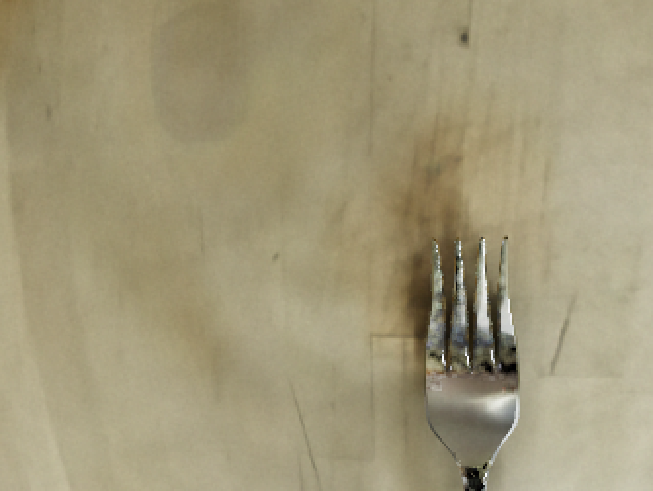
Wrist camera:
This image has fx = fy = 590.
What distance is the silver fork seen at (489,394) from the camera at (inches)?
around 6.0 inches
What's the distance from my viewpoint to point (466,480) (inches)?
around 6.0 inches
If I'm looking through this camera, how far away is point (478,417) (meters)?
around 0.154 meters
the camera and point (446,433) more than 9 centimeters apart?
yes
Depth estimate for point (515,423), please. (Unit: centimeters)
around 15.2 centimeters
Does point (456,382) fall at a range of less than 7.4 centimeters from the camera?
no
